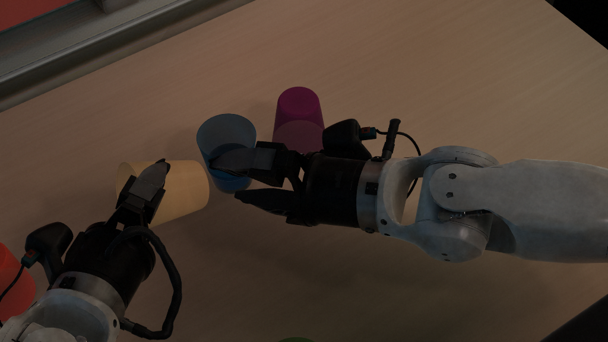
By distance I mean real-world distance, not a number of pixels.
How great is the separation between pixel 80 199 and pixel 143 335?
39.3 cm

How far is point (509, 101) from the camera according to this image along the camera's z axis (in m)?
1.284

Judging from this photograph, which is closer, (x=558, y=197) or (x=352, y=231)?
(x=558, y=197)

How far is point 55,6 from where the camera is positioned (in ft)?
4.301

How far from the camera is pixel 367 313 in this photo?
3.525 feet

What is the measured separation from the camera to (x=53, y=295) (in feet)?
2.659

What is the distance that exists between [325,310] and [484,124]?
375 millimetres

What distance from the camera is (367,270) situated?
1112 millimetres

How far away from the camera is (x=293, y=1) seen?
4.675ft

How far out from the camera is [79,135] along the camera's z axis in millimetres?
1258

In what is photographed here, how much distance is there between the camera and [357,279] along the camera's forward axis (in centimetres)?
110.4

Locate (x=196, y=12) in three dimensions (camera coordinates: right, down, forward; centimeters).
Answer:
(-17.2, -25.4, 142.4)

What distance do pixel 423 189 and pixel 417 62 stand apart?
49.2 centimetres

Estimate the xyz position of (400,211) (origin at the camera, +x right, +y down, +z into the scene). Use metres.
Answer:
(0.100, 0.042, 0.921)

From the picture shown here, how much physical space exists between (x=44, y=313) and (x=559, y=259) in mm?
491

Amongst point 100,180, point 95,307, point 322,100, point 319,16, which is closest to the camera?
point 95,307

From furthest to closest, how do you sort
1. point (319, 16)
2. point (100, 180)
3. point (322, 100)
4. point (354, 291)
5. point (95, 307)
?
point (319, 16), point (322, 100), point (100, 180), point (354, 291), point (95, 307)

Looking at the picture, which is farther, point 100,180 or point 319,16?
point 319,16

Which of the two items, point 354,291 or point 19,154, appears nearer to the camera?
point 354,291

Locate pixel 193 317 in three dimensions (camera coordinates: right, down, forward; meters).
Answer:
(-0.134, 0.178, 1.075)

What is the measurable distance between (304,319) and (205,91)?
1.336 ft

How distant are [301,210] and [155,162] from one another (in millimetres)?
164

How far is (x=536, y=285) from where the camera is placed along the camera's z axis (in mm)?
1095
